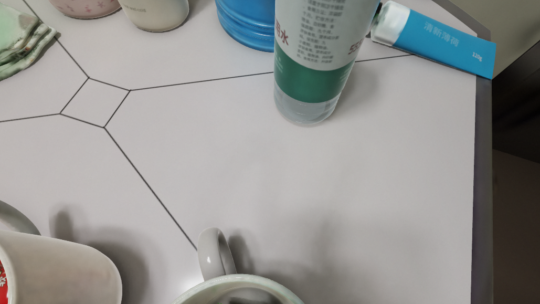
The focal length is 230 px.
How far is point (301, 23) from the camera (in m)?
0.125
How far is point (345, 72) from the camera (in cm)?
16.0
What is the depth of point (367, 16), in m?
0.124
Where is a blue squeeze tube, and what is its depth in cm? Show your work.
Location: (425, 39)
Edge pixels: (376, 18), (494, 57)
Size in the image = √((494 − 376)² + (57 − 18)²) = 124 px
Actual size ≈ 14.0 cm
Depth = focal length × actual size ÷ size in the image = 230 × 14.0 ÷ 124 = 26.0 cm
